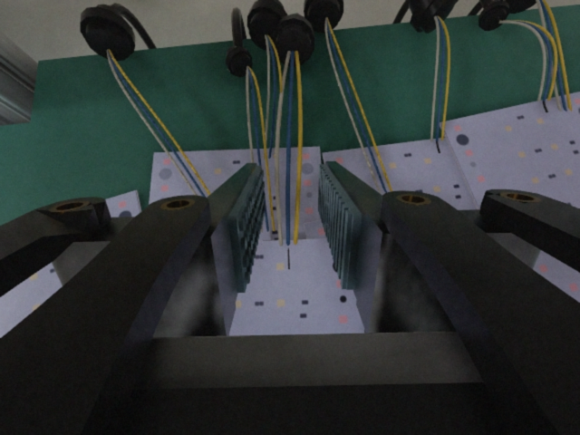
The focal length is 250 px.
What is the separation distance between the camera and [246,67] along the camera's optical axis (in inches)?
5.52

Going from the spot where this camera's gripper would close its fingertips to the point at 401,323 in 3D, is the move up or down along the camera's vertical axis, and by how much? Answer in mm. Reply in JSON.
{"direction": "down", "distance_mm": 35}

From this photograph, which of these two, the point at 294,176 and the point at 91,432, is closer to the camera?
the point at 91,432

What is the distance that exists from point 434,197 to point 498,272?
2.5cm

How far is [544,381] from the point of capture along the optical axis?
1.6cm

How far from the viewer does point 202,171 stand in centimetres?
13.7

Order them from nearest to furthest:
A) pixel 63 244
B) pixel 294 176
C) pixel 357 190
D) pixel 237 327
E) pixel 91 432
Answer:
pixel 91 432 < pixel 63 244 < pixel 357 190 < pixel 237 327 < pixel 294 176

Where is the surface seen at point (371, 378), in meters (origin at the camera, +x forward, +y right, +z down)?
(0.022, 0.007, 0.014)

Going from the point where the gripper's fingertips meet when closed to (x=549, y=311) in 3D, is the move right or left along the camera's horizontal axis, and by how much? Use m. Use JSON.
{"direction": "right", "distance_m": 0.021}

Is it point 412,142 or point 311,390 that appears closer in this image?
point 311,390

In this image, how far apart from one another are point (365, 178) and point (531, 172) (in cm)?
9.0

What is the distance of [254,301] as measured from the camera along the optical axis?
0.12 meters

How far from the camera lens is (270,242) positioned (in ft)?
0.40

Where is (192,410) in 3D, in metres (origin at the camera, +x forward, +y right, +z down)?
(0.019, -0.007, 0.014)

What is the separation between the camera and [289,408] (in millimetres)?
19

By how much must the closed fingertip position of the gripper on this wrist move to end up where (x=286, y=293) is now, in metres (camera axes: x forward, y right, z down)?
(0.003, -0.002, 0.048)

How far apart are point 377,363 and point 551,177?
0.578 ft

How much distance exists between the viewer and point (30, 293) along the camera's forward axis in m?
0.12

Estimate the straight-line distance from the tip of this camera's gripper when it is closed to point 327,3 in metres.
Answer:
0.12

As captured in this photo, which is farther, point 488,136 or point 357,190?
point 488,136

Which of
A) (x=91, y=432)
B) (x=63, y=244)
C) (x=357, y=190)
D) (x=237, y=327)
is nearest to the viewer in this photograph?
(x=91, y=432)

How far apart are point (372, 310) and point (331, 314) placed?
6.8 cm

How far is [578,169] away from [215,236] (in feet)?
0.64

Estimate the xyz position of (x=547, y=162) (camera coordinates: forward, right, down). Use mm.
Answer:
(136, 140, -30)

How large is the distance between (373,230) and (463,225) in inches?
0.62

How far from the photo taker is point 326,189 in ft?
0.30

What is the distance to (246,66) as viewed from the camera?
140 millimetres
